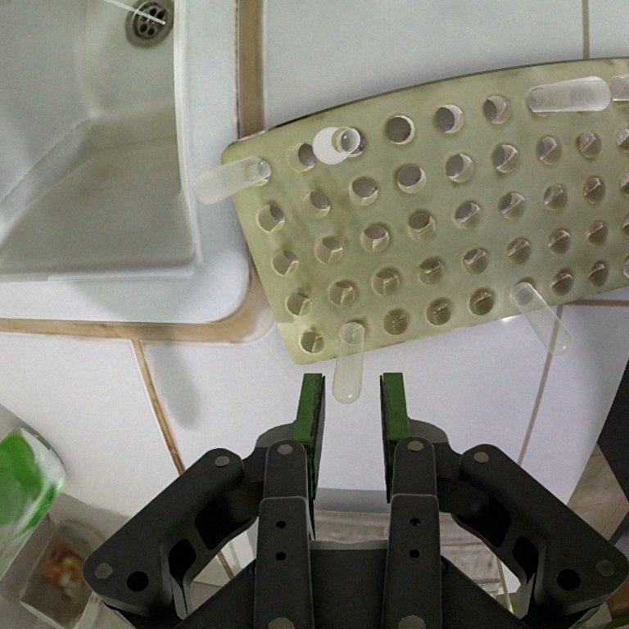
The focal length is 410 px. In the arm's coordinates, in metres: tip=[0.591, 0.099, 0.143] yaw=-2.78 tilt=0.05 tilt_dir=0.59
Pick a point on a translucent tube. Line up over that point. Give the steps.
Translucent tube: pixel (350, 343)
Where the gripper would land: (359, 322)
Offset right in the image ≈ -0.002 m
Offset up in the image ≈ 0.011 m, after correcting for the viewing angle (in raw pixels, the point is below the landing spot)
Image right, in the arm's axes = (cos(yaw), sin(yaw)) = (cos(-2.78), sin(-2.78)) = (-0.935, -0.354)
Image up, in the arm's axes = (-sin(yaw), cos(yaw)) = (0.354, -0.935)
Move = offset right × image right + offset up × image up = -0.002 × (-0.935, -0.354) + 0.011 × (0.354, -0.935) = (0.006, -0.010) m
New position = tip + move = (0.591, 0.099) + (0.006, -0.010) = (0.597, 0.089) m
Distance to move = √(0.006² + (-0.010)²) = 0.012 m
Already lined up (within 0.02 m)? 0.012 < 0.02, so yes
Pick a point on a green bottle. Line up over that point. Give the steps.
Green bottle: pixel (21, 462)
Where the gripper would land: (359, 322)
Offset right in the image ≈ -0.302 m
Offset up in the image ≈ -0.125 m
Image right, in the arm's axes = (cos(yaw), sin(yaw)) = (cos(-2.78), sin(-2.78)) = (-0.935, -0.354)
Image up, in the arm's axes = (-sin(yaw), cos(yaw)) = (0.354, -0.935)
Move = offset right × image right + offset up × image up = -0.302 × (-0.935, -0.354) + (-0.125) × (0.354, -0.935) = (0.238, 0.224) m
New position = tip + move = (0.591, 0.099) + (0.238, 0.224) = (0.829, 0.323) m
Distance to move = √(0.238² + 0.224²) = 0.327 m
Already lined up (within 0.02 m)? 0.327 ≥ 0.02, so no
